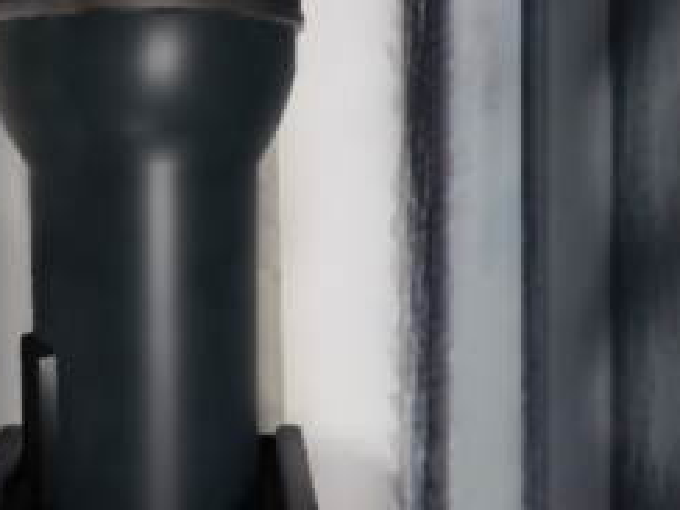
Looking at pixel x=57, y=291 and pixel x=399, y=313, the one further back is pixel x=399, y=313.
The segment joining pixel x=335, y=59 and pixel x=550, y=282 has a length of two inches.
Of the two, pixel x=68, y=235 and pixel x=550, y=282, the one nearest the camera is pixel x=68, y=235.
In camera coordinates, pixel x=71, y=174 has a depth of four inches.
Along the camera's viewing axis, pixel x=96, y=207 is four inches out.
From the lens, pixel x=335, y=59 is about five inches away.
